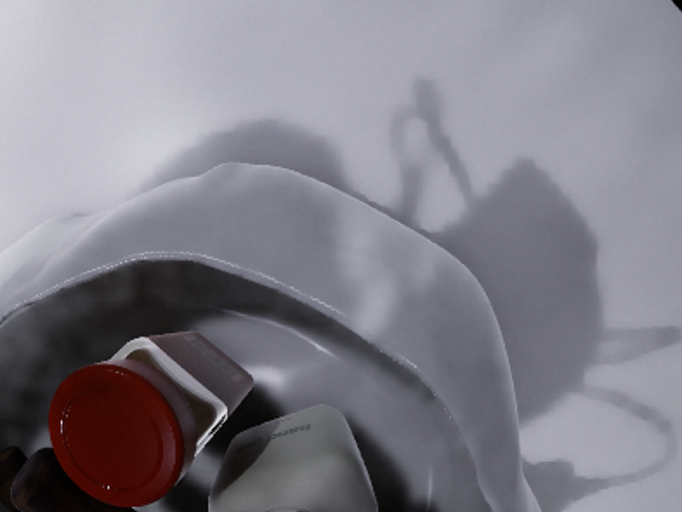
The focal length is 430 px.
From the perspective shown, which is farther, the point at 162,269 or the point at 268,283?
the point at 162,269

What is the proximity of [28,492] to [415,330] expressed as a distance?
0.468 ft

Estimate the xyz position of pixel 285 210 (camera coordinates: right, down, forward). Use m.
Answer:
(-0.021, -0.017, 0.163)

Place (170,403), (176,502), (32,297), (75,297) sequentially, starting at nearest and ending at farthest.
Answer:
(170,403) < (32,297) < (75,297) < (176,502)

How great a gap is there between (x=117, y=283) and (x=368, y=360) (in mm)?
126

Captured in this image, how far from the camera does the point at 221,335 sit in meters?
0.202

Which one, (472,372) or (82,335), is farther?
(82,335)

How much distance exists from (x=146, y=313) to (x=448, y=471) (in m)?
0.173

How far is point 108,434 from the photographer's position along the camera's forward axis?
0.324 ft

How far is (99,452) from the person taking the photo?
0.098 metres

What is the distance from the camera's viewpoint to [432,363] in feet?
0.444

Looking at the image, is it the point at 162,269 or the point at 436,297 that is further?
the point at 162,269

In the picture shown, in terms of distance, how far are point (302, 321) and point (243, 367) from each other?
1.46 inches

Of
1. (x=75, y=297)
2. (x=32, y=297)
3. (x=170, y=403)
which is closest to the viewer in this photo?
(x=170, y=403)

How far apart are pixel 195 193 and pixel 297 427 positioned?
104 mm

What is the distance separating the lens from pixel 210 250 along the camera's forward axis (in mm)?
151

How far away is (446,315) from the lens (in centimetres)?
14.8

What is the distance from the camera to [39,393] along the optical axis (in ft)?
0.607

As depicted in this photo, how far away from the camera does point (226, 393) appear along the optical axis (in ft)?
0.479

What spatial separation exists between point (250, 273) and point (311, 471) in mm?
71

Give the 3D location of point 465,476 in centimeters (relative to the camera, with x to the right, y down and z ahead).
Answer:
(6.4, 10.9, 18.8)

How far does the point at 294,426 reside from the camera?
0.161 metres

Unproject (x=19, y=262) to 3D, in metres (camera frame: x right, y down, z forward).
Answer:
(-0.146, 0.005, 0.157)
